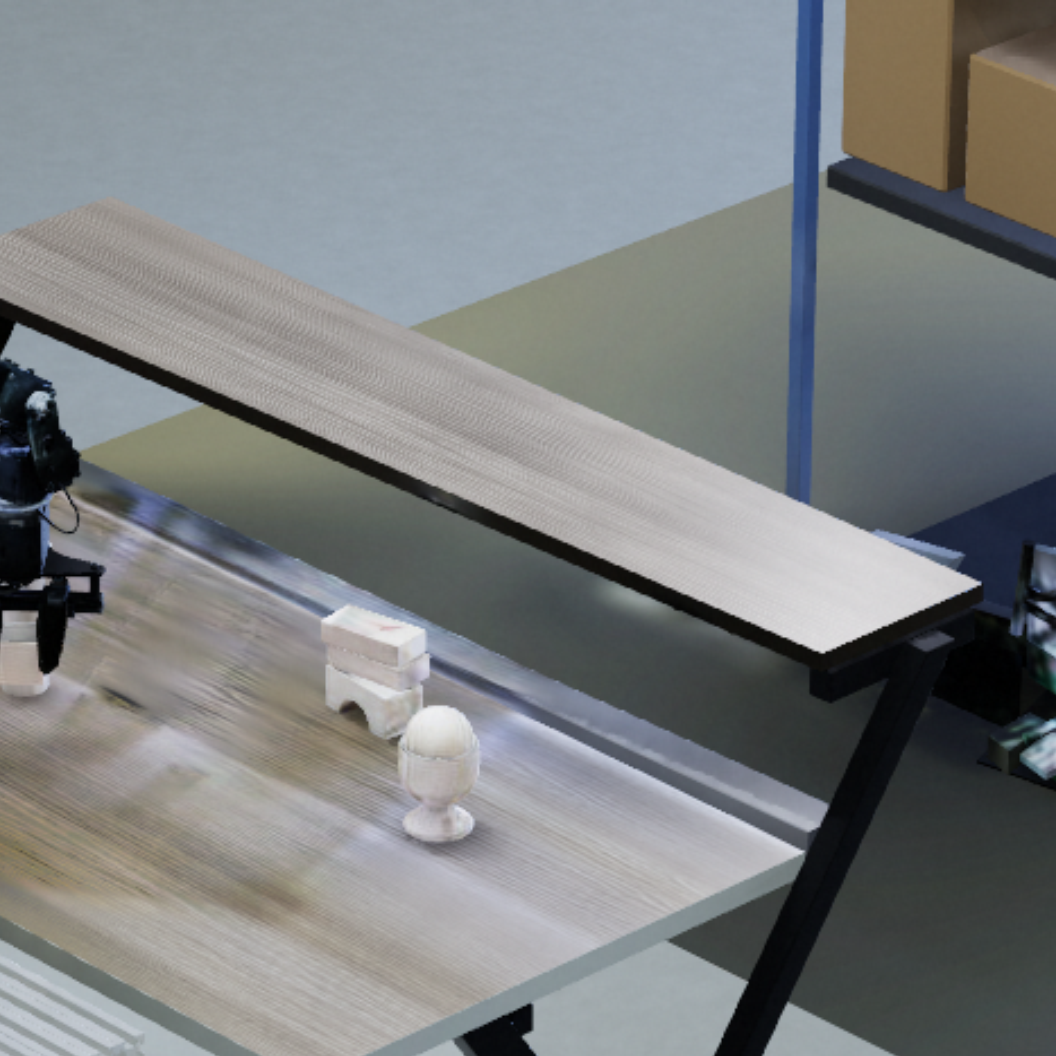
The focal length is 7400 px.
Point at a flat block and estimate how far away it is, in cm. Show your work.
Pixel: (385, 638)
Edge pixels: (323, 619), (422, 652)
Size in pixels = √((422 − 323)² + (652 − 619)²) = 104 px
Physical size ≈ 6.5 cm
Depth = focal length × physical size ÷ size in pixels = 7400 × 6.5 ÷ 104 = 462.5 cm
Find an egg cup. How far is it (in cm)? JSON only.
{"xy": [444, 817], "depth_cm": 443.0}
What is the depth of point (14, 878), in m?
4.37
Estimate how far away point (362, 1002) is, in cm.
425.3
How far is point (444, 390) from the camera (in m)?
4.69
